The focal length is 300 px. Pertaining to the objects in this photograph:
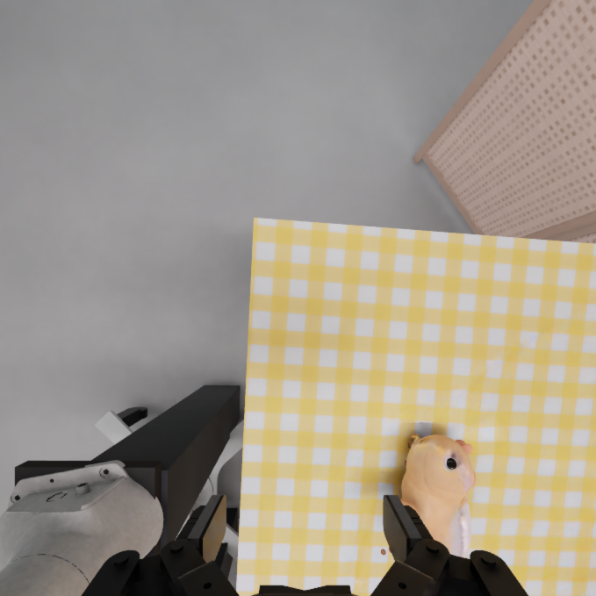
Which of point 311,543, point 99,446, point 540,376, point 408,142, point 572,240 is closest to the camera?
point 311,543

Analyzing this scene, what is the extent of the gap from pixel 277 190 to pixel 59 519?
3.795ft

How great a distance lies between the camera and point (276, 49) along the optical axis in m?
1.324

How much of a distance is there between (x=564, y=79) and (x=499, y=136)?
202 mm

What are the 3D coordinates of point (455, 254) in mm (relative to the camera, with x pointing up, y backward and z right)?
(57, -497, 258)

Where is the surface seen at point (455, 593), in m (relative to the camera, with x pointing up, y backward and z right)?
(-0.110, -0.091, 0.058)

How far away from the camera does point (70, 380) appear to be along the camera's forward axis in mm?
1136

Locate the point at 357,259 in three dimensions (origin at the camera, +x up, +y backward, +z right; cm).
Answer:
(4.8, -49.1, 9.7)

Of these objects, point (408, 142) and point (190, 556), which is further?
point (408, 142)

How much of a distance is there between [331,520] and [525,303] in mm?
482

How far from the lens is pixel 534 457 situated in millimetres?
457

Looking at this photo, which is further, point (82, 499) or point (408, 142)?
point (408, 142)

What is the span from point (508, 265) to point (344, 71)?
45.72 inches

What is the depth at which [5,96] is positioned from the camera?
4.158 ft

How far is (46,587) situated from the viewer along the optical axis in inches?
9.80

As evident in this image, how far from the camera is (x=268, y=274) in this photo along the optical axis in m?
0.483

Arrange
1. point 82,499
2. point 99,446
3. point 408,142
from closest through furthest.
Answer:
point 82,499
point 99,446
point 408,142

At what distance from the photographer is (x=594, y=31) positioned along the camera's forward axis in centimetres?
64.1

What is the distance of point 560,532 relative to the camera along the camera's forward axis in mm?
442

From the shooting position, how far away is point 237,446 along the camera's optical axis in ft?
3.060

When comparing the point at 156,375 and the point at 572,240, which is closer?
the point at 572,240

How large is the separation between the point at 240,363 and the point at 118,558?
1096 mm

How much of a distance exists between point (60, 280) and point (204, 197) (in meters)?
0.638
